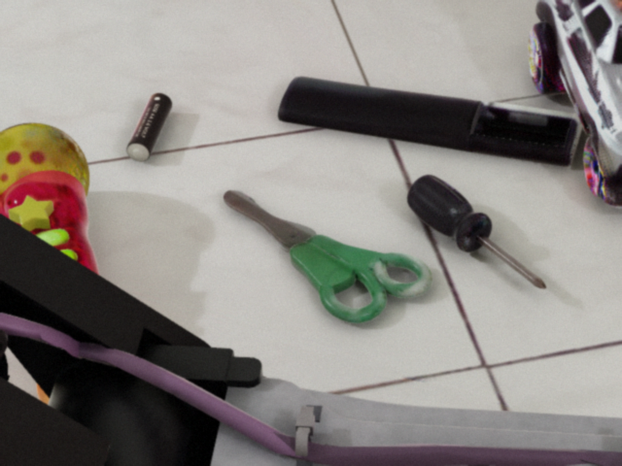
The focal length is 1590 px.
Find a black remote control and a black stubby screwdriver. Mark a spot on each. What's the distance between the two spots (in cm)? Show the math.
Black remote control: pixel (484, 137), depth: about 89.1 cm
Black stubby screwdriver: pixel (427, 192), depth: about 83.8 cm
Gap across the image: about 4.8 cm
Depth gap = 89.1 - 83.8 = 5.3 cm
Total distance = sqrt(gap across the image^2 + depth gap^2) = sqrt(4.8^2 + 5.3^2) = 7.2 cm
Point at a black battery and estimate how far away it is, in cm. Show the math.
Position in the image: (151, 122)
Edges: (138, 122), (161, 132)
Size in the image = sqrt((161 - 138)^2 + (132 - 122)^2) = 25 px
True size: about 1.4 cm
Depth = focal length * true size / size in the image = 1590 * 1.4 / 25 = 89.0 cm
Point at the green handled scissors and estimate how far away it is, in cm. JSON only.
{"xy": [339, 263], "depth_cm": 81.8}
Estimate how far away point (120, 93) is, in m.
0.949
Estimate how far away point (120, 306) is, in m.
0.532
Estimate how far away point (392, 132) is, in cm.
90.3
